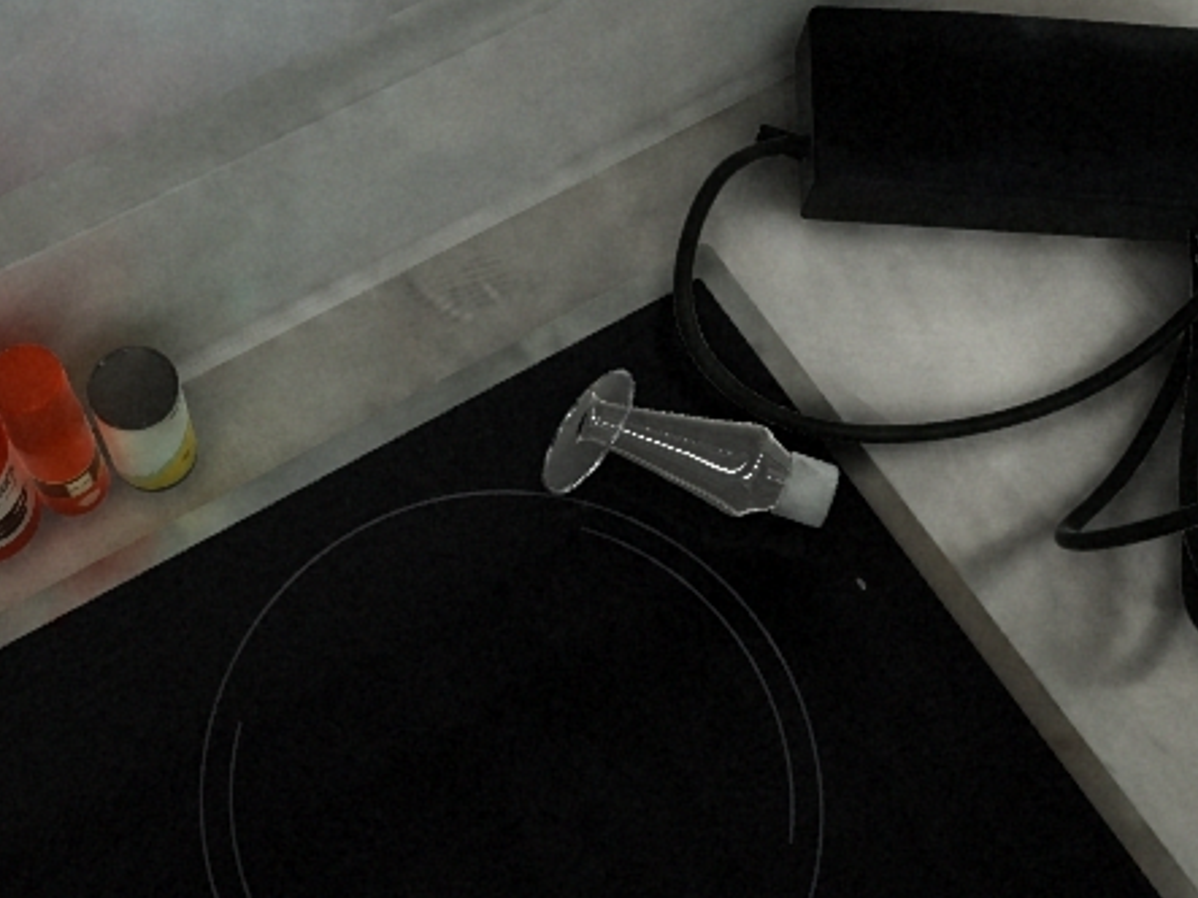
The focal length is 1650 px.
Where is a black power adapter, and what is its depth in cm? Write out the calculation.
Pixel: (1115, 144)
Opposite edges: (1104, 237), (1131, 24)
Apparent span = √((1131 − 1104)² + (237 − 24)²) = 215 px
Physical span ≈ 7.7 cm
Depth = focal length × physical span / apparent span = 1650 × 7.7 / 215 = 59.1 cm
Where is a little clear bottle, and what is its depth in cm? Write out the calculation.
Pixel: (717, 450)
Opposite edges: (557, 428), (821, 461)
Apparent span = √((821 − 557)² + (461 − 428)²) = 266 px
Physical span ≈ 8.1 cm
Depth = focal length × physical span / apparent span = 1650 × 8.1 / 266 = 50.2 cm
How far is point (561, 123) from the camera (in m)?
0.54
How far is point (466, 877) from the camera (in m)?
0.46
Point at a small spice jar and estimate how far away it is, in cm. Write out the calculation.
Pixel: (155, 423)
Opposite edges: (103, 435), (183, 403)
Apparent span = √((183 − 103)² + (435 − 403)²) = 86 px
Physical span ≈ 2.5 cm
Depth = focal length × physical span / apparent span = 1650 × 2.5 / 86 = 48.0 cm
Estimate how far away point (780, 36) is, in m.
0.57
